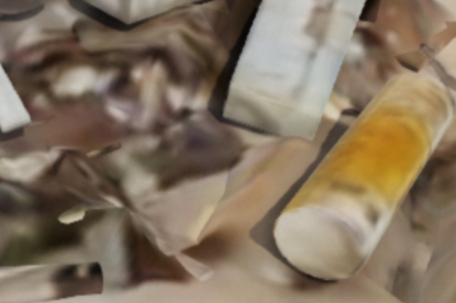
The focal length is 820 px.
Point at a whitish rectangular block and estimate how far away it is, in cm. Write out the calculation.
Location: (299, 31)
Opposite edges: (254, 19), (345, 53)
Apparent size = sqrt((345 - 254)**2 + (53 - 19)**2) = 97 px
Actual size ~ 1.8 cm
Distance = focal length * actual size / apparent size = 820 * 1.8 / 97 = 15.2 cm
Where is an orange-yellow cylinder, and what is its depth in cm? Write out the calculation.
Location: (362, 178)
Opposite edges: (333, 147), (402, 201)
Apparent size = sqrt((402 - 333)**2 + (201 - 147)**2) = 88 px
Actual size ~ 1.4 cm
Distance = focal length * actual size / apparent size = 820 * 1.4 / 88 = 13.0 cm
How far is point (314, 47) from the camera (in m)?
0.15
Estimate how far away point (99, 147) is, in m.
0.14
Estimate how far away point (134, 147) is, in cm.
14.4
